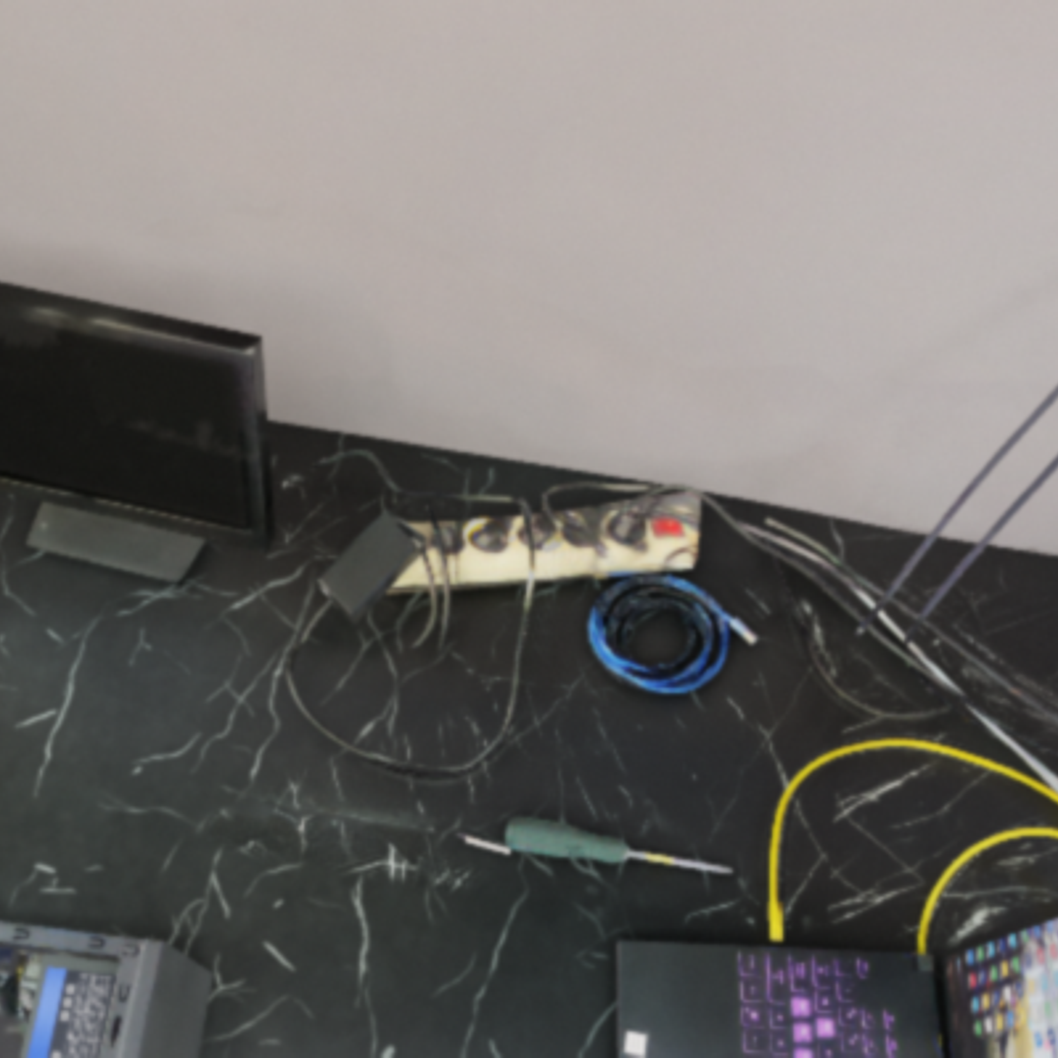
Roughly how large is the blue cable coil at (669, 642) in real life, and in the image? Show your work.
Physical span ~ 12.4 cm
Edges: (613, 586), (708, 681)
Apparent span = sqrt((708 - 613)**2 + (681 - 586)**2) = 134 px
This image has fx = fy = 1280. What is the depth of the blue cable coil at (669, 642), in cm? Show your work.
Distance from the camera = focal length * physical span / apparent span = 1280 * 12.4 / 134 = 118.4 cm
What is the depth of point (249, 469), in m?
1.08
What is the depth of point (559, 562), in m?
1.21
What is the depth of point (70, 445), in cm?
112.2
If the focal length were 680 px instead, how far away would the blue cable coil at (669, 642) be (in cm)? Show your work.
Distance from the camera = focal length * physical span / apparent span = 680 * 12.4 / 134 = 62.9 cm
